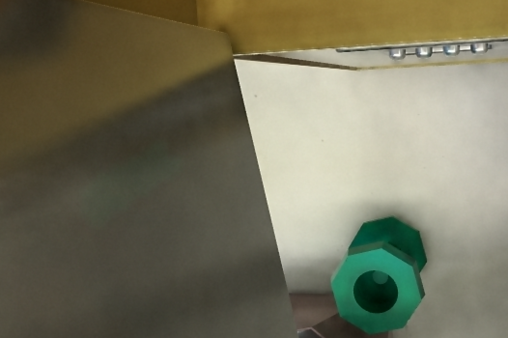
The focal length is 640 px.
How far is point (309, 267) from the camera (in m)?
1.163
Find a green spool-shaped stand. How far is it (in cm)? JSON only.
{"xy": [391, 288], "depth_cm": 97.8}
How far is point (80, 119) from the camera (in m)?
0.198
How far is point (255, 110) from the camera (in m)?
1.137
